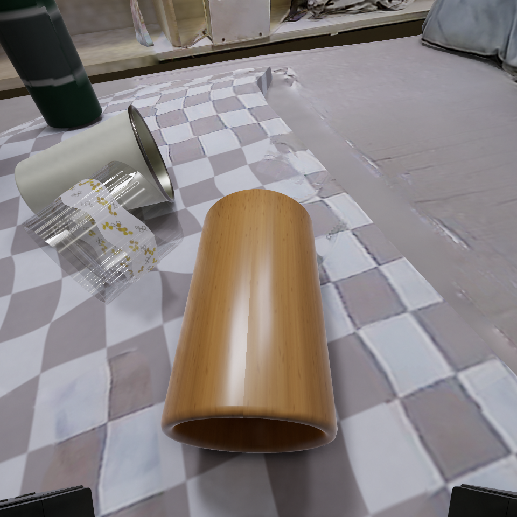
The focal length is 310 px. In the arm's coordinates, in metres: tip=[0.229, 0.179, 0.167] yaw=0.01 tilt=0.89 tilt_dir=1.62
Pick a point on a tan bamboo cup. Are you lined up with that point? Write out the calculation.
Tan bamboo cup: pixel (265, 362)
Going straight down, the gripper lands at: (275, 499)
Offset right in the picture ~ -0.002 m
Offset up in the picture ~ 0.035 m
Picture right, in the arm's axes = (cos(yaw), sin(yaw)) = (cos(0.01), sin(0.01)) = (1.000, 0.010)
Picture up, in the arm's axes = (-sin(yaw), cos(yaw)) = (-0.010, 1.000)
Move = offset right * picture right + offset up * picture up = -0.002 * (1.000, 0.010) + 0.035 * (-0.010, 1.000) = (-0.002, 0.035) m
Goal = tip + move = (0.229, 0.179) + (-0.002, 0.035) = (0.227, 0.214) m
Length of the move = sqrt((-0.002)**2 + 0.035**2) = 0.035 m
Lined up (within 0.02 m)? 0.035 >= 0.02, so no
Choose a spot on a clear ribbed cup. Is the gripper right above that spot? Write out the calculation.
Clear ribbed cup: pixel (89, 245)
Going straight down, the gripper lands at: (275, 499)
Offset right in the picture ~ -0.100 m
Offset up in the picture ~ 0.109 m
Picture right, in the arm's axes = (cos(yaw), sin(yaw)) = (cos(0.01), sin(0.01)) = (1.000, 0.010)
Picture up, in the arm's axes = (-sin(yaw), cos(yaw)) = (-0.010, 1.000)
Move = offset right * picture right + offset up * picture up = -0.100 * (1.000, 0.010) + 0.109 * (-0.010, 1.000) = (-0.101, 0.108) m
Goal = tip + move = (0.229, 0.179) + (-0.101, 0.108) = (0.128, 0.287) m
Length of the move = sqrt((-0.101)**2 + 0.108**2) = 0.148 m
Lined up (within 0.02 m)? 0.148 >= 0.02, so no
